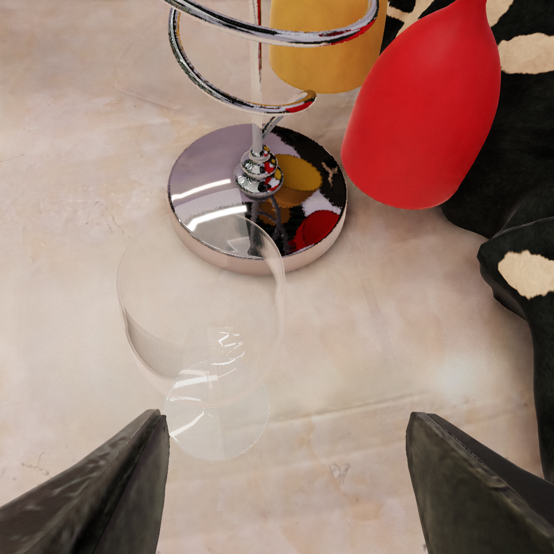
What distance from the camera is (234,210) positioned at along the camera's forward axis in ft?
1.27

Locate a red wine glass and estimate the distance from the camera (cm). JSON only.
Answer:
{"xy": [421, 153], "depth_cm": 29.2}

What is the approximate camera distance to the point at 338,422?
336 millimetres

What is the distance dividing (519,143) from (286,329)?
195 millimetres

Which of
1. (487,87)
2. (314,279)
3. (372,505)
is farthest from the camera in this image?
(314,279)

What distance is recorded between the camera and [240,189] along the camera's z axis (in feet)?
1.30

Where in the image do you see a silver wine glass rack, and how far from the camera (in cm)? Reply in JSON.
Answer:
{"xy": [249, 159], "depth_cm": 38.5}

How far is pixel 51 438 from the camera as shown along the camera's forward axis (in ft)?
1.05

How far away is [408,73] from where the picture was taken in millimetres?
272

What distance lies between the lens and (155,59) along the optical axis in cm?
51.6

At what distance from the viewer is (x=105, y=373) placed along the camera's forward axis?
0.34 metres

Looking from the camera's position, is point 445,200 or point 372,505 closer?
point 372,505

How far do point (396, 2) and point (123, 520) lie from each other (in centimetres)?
43.2

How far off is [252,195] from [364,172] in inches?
3.97

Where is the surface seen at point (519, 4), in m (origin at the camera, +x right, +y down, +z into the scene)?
(0.157, -0.176, 0.342)

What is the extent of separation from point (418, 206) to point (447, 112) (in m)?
0.07

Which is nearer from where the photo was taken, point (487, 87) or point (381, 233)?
point (487, 87)

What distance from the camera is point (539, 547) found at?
6.6cm

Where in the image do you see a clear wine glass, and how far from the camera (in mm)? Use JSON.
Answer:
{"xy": [223, 275], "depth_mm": 265}

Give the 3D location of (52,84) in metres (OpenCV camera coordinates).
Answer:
(-0.207, -0.177, 0.488)
